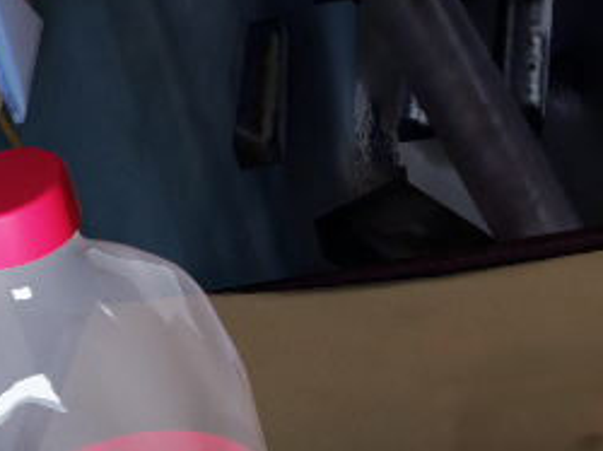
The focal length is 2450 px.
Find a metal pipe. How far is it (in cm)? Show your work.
Pixel: (425, 49)
Edges: (410, 89), (484, 47)
Apparent size = sqrt((484 - 410)^2 + (89 - 47)^2) = 85 px
Actual size ≈ 4.0 cm
Depth = focal length * actual size / apparent size = 2450 * 4.0 / 85 = 115.3 cm
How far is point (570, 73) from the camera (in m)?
2.000
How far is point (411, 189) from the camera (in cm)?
161.9
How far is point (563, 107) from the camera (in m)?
1.967
